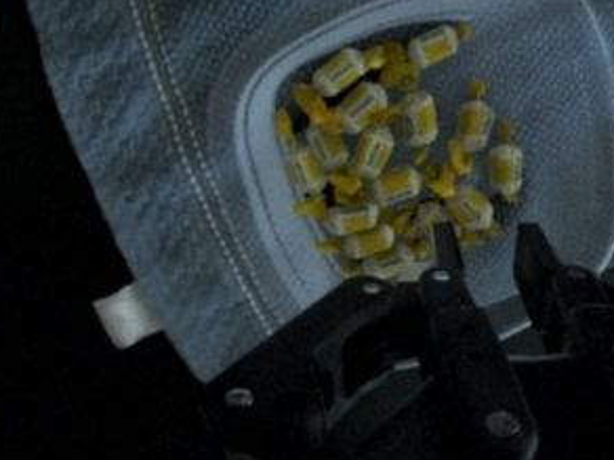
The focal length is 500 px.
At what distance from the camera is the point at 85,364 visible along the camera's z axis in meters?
0.308

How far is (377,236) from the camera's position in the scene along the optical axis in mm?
249

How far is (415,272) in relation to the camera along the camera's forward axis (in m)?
0.138

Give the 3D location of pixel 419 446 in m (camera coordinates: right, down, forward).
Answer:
(0.017, 0.036, 0.076)

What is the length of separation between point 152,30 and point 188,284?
13.6 cm

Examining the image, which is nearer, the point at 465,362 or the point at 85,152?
the point at 465,362

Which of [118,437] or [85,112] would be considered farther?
[118,437]

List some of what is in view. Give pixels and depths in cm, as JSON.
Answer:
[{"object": "sweet", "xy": [472, 122], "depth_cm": 22.3}]

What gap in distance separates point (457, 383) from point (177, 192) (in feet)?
0.654

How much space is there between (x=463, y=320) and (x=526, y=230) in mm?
70

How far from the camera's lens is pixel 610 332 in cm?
8.7

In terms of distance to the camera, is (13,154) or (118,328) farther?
(118,328)

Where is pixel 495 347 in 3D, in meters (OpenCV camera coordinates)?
(0.035, 0.023, 0.087)

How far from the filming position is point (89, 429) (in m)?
0.334

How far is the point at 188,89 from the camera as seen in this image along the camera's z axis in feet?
0.766

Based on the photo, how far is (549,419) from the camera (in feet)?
0.251

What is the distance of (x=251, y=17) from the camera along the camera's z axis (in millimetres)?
216

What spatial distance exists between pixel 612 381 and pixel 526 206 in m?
0.197
